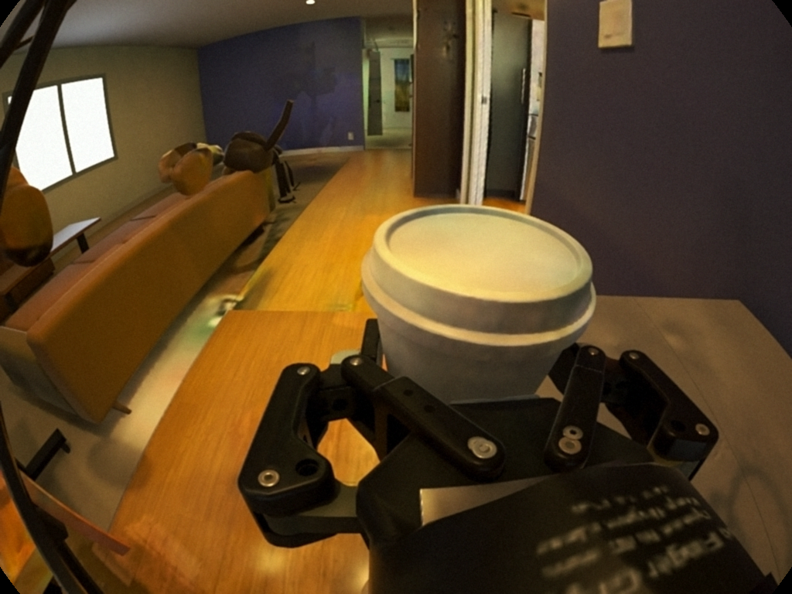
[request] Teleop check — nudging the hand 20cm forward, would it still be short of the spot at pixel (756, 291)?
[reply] no
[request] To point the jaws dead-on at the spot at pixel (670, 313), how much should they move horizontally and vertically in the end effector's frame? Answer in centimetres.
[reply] right by 25.5 / down by 3.5
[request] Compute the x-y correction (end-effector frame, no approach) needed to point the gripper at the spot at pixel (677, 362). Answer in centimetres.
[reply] right by 20.8 / down by 5.1
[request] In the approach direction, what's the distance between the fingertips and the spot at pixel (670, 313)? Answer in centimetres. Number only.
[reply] 8.3
